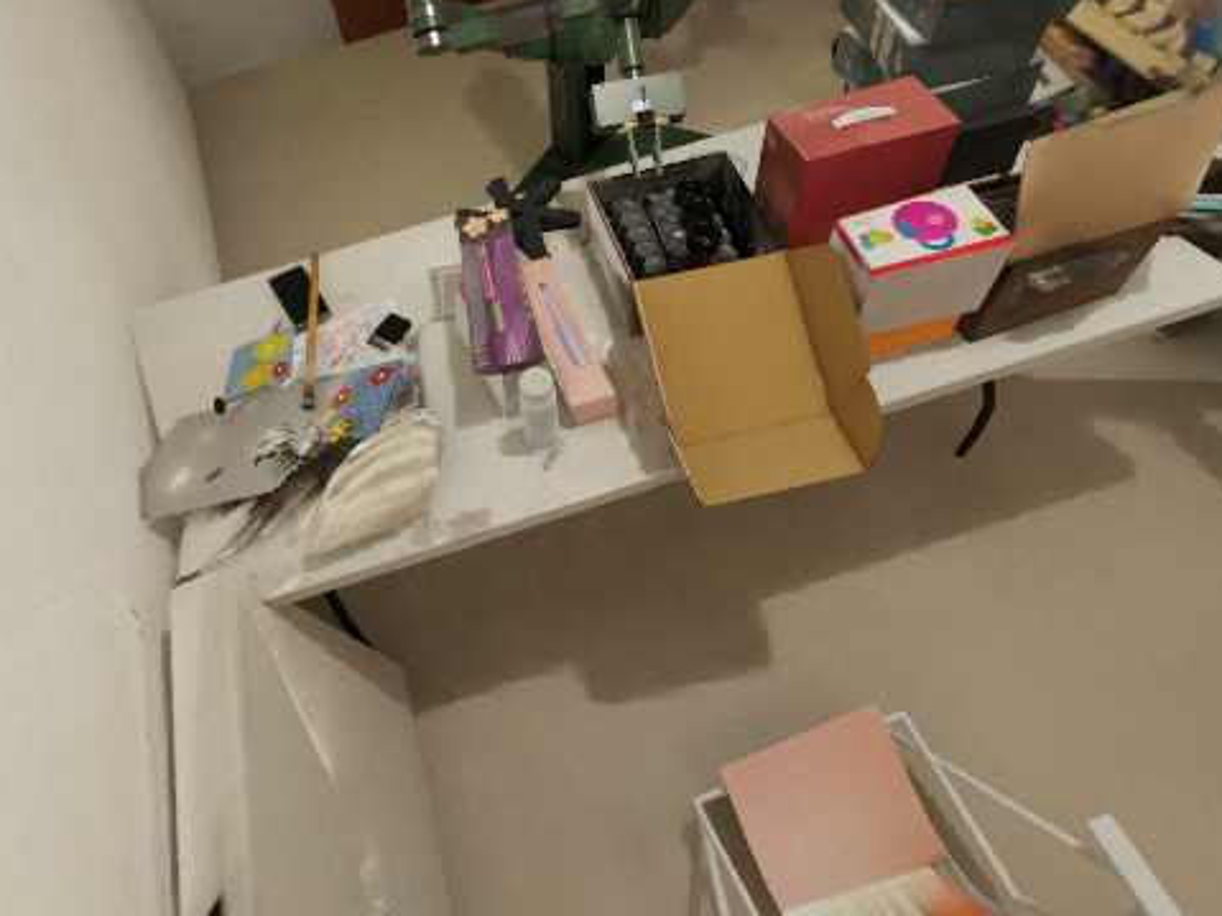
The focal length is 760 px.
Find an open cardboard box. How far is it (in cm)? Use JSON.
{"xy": [748, 414], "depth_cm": 119.1}
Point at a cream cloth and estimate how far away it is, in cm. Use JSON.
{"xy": [353, 503], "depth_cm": 112.1}
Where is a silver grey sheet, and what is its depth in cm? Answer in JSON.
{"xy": [164, 486], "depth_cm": 125.6}
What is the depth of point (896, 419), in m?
1.965
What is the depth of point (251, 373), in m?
1.380
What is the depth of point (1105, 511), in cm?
176.5
